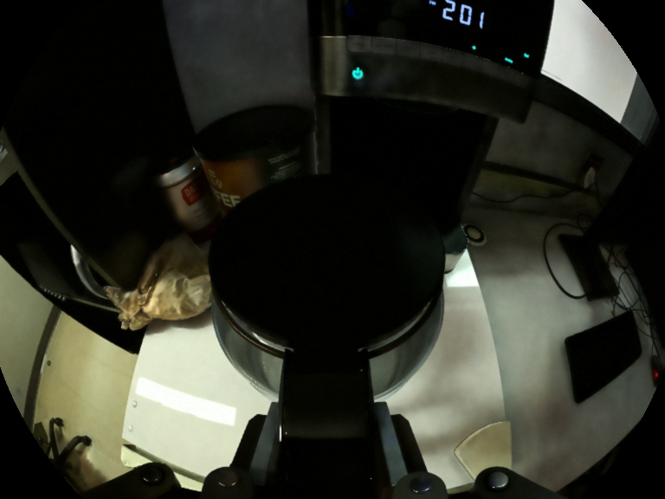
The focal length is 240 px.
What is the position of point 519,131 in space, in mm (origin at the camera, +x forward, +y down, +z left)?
(440, -303, -480)

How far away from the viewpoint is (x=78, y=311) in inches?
25.61

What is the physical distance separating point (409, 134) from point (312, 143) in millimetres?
147

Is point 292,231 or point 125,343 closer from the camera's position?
point 292,231

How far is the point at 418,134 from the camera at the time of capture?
31.1cm

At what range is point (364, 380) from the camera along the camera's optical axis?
66mm

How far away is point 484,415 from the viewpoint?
19.6 centimetres

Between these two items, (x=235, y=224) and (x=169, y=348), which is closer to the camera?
(x=235, y=224)

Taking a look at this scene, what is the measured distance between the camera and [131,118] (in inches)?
8.76

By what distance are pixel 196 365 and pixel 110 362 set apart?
4.766ft

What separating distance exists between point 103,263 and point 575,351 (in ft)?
2.78

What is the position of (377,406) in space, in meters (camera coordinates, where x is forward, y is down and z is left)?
(0.072, 0.055, -0.016)

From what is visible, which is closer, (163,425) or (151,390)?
(163,425)

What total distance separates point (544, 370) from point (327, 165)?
1.820ft

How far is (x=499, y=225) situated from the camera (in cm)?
56.9

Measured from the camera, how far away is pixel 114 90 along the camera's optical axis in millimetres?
175

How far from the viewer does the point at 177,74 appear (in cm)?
29.7
